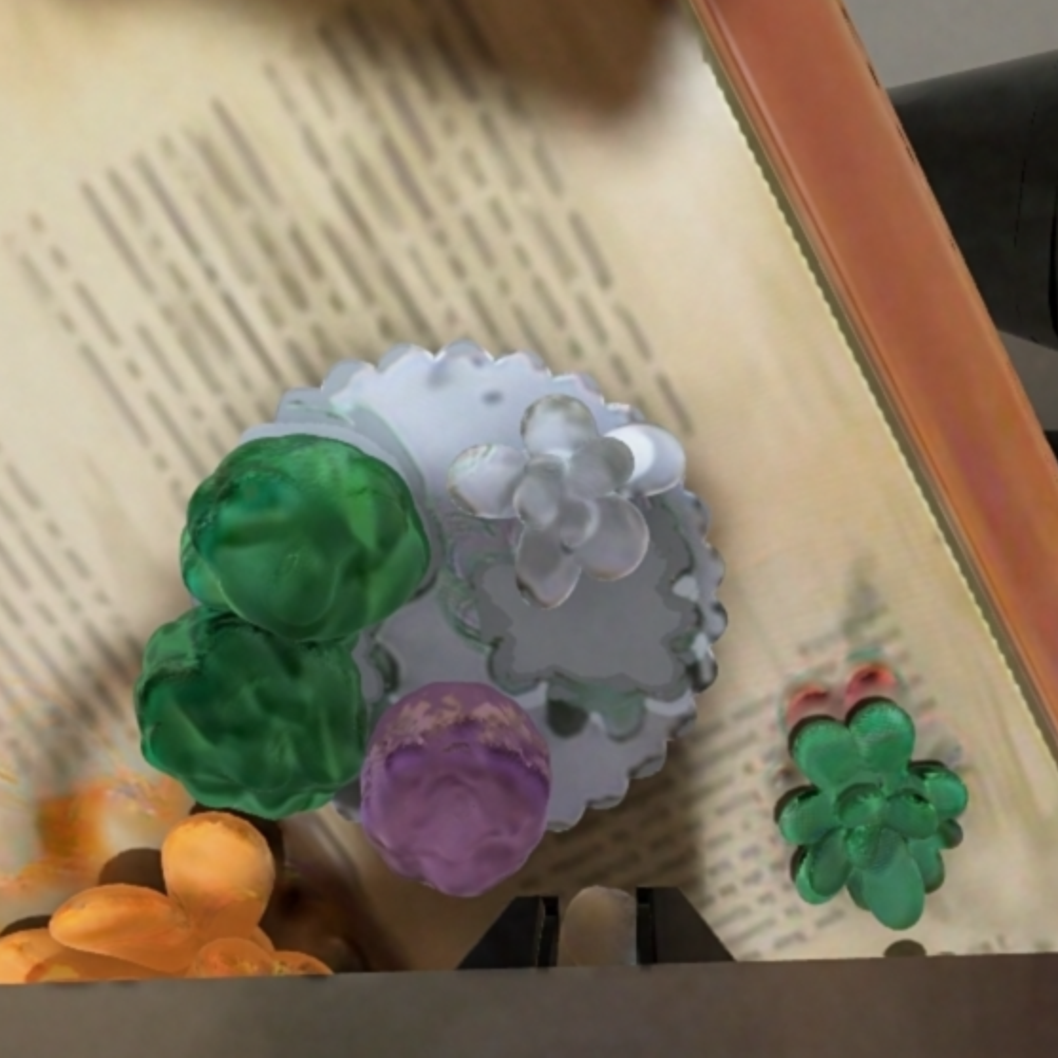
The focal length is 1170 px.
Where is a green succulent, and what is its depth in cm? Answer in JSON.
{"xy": [886, 831], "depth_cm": 17.5}
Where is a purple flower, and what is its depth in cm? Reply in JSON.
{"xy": [426, 794], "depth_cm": 14.3}
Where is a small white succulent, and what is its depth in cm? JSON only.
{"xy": [559, 510], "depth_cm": 13.7}
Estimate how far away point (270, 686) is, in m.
0.137
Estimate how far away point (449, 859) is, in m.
0.145
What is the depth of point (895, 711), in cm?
17.1
